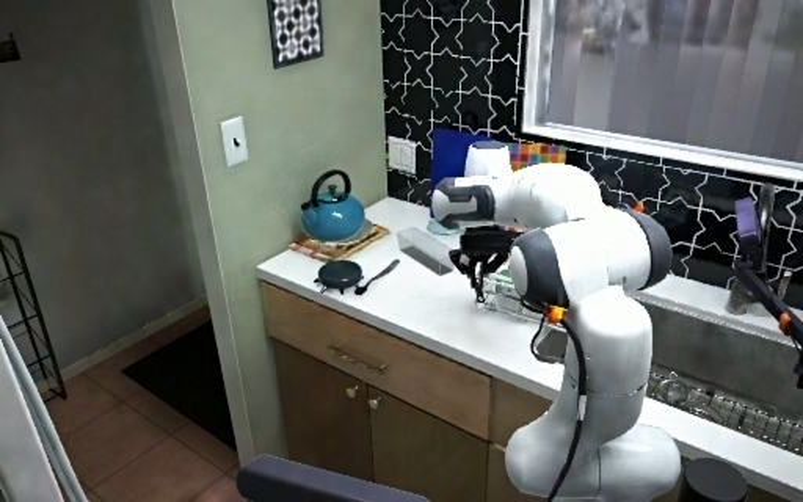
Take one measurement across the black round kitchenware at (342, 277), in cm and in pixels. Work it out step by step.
Physical span ~ 12.5 cm
Edges: (318, 277), (363, 277)
Span in the image = 363 - 318 = 45 px
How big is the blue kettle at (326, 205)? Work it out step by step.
Physical span ~ 20.2 cm
Edges: (315, 181), (343, 241)
Span in the image = sqrt((343 - 315)**2 + (241 - 181)**2) = 66 px
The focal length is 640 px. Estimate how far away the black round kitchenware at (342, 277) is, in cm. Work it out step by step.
Distance from the camera = focal length * physical span / span in the image = 640 * 12.5 / 45 = 177.8 cm
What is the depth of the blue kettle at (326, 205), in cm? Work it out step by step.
Distance from the camera = focal length * physical span / span in the image = 640 * 20.2 / 66 = 195.9 cm
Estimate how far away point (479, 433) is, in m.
1.62
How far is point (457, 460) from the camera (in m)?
1.73
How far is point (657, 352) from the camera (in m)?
1.78
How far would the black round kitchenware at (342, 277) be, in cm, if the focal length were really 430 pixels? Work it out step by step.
Distance from the camera = focal length * physical span / span in the image = 430 * 12.5 / 45 = 119.4 cm
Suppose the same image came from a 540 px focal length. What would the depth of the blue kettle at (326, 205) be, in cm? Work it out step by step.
Distance from the camera = focal length * physical span / span in the image = 540 * 20.2 / 66 = 165.3 cm
